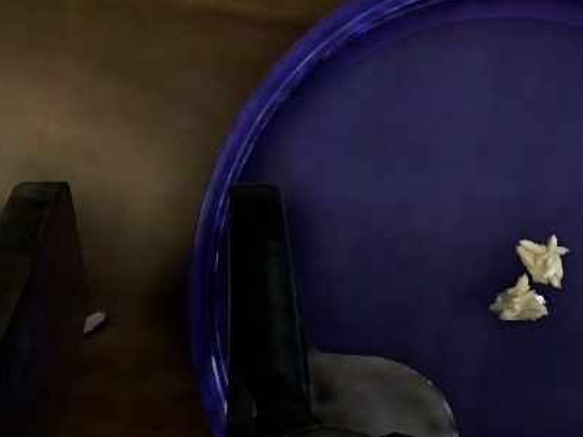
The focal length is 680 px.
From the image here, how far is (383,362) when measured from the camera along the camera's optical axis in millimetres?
62

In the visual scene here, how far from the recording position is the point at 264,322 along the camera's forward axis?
0.06 m

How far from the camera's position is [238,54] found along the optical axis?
0.342 ft

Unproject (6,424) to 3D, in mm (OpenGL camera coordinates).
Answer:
(-26, -18, -59)

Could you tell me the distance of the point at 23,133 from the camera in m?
0.10

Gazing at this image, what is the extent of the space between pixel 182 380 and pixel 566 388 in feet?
0.19

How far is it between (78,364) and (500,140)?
7.3cm

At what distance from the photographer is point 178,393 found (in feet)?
0.34

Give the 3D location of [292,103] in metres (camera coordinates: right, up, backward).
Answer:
(0.000, 0.018, -0.103)

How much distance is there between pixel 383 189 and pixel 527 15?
3.5 centimetres

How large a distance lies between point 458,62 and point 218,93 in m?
0.04

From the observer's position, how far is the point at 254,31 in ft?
0.34

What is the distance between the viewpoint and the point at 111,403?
10.2 cm

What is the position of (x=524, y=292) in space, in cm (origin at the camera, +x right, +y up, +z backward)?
(3.3, -1.0, -9.9)

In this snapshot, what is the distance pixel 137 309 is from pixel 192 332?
0.061ft

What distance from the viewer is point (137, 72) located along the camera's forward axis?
103 millimetres

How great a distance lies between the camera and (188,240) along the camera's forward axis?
0.10 m
